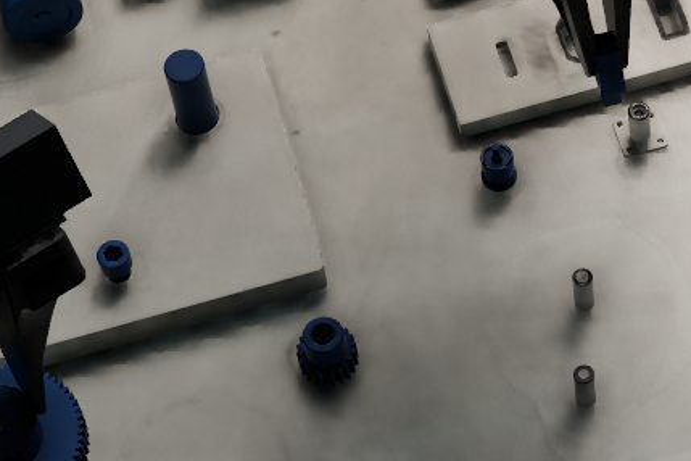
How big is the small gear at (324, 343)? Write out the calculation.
Actual size ≈ 2.6 cm
Edge pixels: (318, 317), (335, 384)
Size in pixels = √((335 − 318)² + (384 − 317)²) = 69 px
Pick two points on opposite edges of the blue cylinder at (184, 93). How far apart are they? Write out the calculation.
Actual size ≈ 1.6 cm
Edge pixels: (170, 97), (210, 87)
Size in pixels = √((210 − 170)² + (97 − 87)²) = 41 px
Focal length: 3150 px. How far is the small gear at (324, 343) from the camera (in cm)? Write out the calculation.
Depth = focal length × actual size / size in pixels = 3150 × 2.6 / 69 = 118.7 cm
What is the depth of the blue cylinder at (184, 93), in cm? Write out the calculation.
Depth = focal length × actual size / size in pixels = 3150 × 1.6 / 41 = 122.9 cm
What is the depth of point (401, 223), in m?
1.198
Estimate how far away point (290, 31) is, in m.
1.253
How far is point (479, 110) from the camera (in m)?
1.212
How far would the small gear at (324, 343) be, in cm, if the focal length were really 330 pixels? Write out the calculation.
Depth = focal length × actual size / size in pixels = 330 × 2.6 / 69 = 12.4 cm
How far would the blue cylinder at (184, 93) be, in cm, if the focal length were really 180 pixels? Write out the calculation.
Depth = focal length × actual size / size in pixels = 180 × 1.6 / 41 = 7.0 cm
